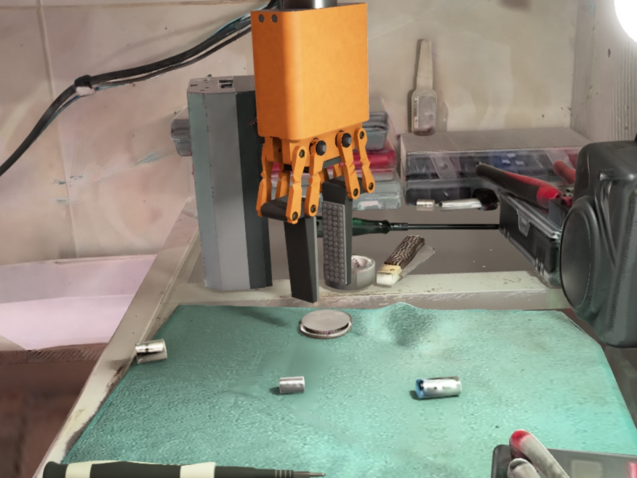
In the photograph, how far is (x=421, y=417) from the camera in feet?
1.603

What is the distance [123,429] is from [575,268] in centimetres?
33.1

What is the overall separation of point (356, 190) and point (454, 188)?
1.105ft

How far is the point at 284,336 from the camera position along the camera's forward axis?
60.2cm

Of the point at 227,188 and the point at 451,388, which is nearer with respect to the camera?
the point at 451,388

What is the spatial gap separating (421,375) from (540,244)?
0.218 m

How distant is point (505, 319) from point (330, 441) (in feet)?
0.683

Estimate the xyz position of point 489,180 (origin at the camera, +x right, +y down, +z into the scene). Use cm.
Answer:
(16.8, -5.8, 79.9)

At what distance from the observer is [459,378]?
20.06 inches

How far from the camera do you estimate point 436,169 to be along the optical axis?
902 millimetres

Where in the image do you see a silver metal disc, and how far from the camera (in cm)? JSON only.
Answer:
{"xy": [337, 324], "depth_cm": 61.0}

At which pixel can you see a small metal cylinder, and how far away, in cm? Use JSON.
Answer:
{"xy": [440, 385], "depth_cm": 50.6}

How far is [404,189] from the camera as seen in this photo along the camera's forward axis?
927 mm

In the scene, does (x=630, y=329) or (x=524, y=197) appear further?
(x=524, y=197)

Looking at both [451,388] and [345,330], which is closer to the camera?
[451,388]

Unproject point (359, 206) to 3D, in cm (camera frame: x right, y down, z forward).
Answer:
(4.5, -3.6, 90.0)

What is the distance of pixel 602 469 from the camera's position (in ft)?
1.221

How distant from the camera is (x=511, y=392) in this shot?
1.685 ft

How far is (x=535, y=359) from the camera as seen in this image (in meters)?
0.553
